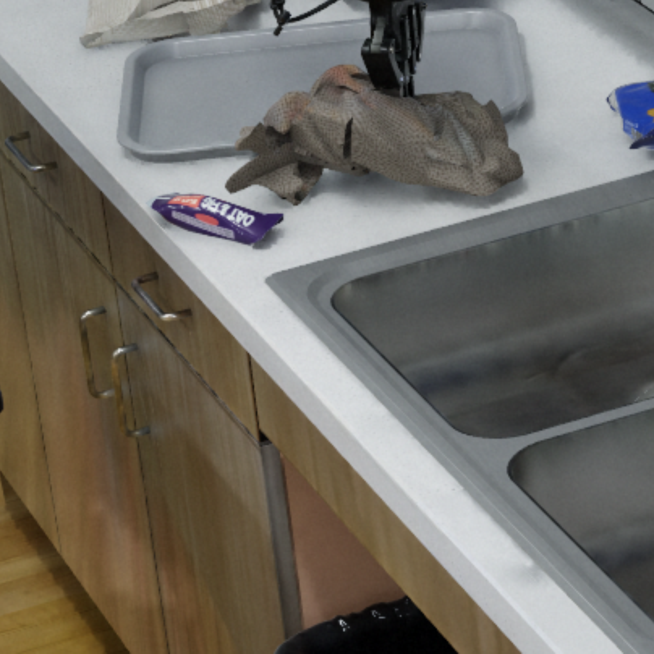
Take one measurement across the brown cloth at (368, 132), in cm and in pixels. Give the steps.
Actual span ≈ 25.4 cm
Edges: (239, 139), (505, 125)
Span in the image = √((505 - 239)² + (139 - 125)²) = 266 px
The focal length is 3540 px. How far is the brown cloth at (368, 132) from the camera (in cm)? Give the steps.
Depth = focal length × actual span / span in the image = 3540 × 25.4 / 266 = 338.0 cm
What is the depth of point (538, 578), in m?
2.715
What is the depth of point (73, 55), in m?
3.815
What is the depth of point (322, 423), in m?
3.036
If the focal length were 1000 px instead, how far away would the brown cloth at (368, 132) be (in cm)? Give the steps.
Depth = focal length × actual span / span in the image = 1000 × 25.4 / 266 = 95.5 cm
